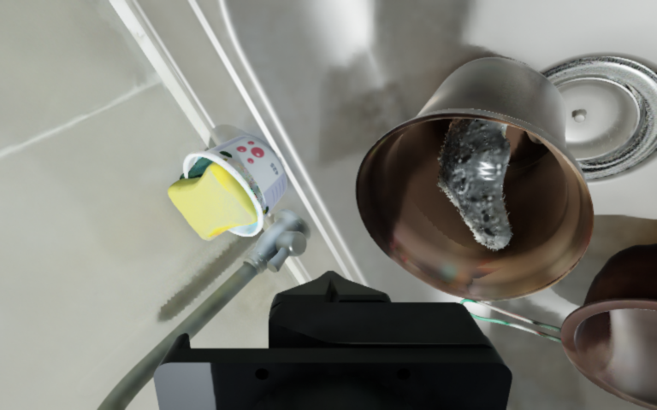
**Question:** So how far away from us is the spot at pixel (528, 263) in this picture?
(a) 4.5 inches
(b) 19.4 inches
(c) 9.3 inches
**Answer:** (c)

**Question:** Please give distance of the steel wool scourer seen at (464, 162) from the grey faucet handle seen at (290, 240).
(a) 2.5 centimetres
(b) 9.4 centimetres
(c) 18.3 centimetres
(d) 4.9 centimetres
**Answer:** (c)

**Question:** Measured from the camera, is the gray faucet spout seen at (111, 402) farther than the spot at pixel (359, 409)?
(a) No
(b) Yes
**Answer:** (b)

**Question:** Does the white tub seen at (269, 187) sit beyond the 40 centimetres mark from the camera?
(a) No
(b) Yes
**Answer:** (a)

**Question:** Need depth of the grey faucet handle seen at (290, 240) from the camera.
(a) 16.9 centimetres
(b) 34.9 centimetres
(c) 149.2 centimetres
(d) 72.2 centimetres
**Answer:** (b)

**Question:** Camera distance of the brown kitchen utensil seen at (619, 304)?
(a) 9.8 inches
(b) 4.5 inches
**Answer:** (a)

